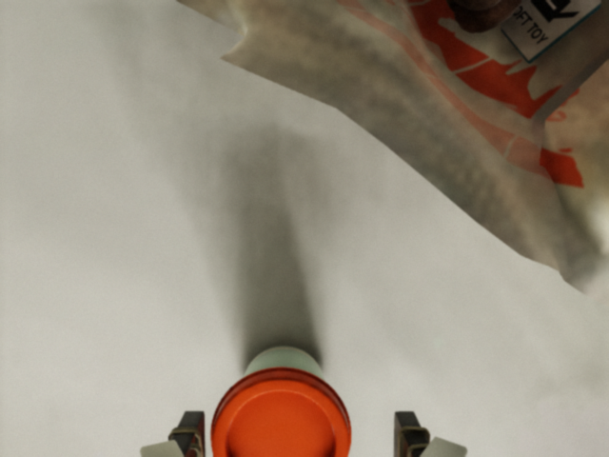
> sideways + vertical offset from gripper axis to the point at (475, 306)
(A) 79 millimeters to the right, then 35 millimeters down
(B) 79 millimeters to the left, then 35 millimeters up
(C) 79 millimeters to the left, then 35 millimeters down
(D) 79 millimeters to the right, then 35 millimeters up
D
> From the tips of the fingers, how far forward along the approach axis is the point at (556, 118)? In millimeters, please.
19 millimeters
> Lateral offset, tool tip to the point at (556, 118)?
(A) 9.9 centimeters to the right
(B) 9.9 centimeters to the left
A
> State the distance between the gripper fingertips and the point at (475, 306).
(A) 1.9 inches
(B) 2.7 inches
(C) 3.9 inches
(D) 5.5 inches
C
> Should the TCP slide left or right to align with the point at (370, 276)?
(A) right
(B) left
A
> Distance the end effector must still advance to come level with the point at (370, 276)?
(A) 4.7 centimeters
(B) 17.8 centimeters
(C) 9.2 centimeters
A
